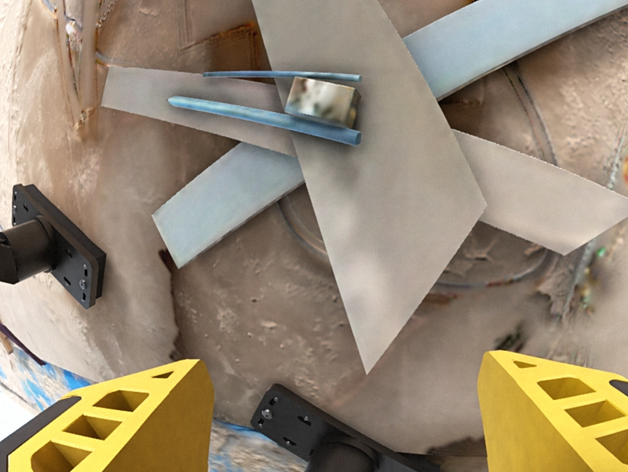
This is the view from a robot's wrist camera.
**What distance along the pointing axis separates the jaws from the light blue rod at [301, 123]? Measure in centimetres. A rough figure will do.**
~13 centimetres.

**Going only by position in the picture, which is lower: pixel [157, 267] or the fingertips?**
The fingertips.

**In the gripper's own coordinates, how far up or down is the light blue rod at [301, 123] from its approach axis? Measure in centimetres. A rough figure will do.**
Up: 4 centimetres.

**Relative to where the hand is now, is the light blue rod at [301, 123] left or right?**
Left.

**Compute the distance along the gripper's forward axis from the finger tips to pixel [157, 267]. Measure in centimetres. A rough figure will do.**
~22 centimetres.

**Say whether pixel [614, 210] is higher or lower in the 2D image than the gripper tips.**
Higher.

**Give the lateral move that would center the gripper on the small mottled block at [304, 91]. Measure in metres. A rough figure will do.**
Left: 0.02 metres.

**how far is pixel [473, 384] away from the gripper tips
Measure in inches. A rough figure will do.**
~9 inches.

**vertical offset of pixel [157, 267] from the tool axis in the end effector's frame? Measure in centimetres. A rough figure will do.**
Down: 10 centimetres.

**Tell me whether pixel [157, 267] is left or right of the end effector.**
Left.

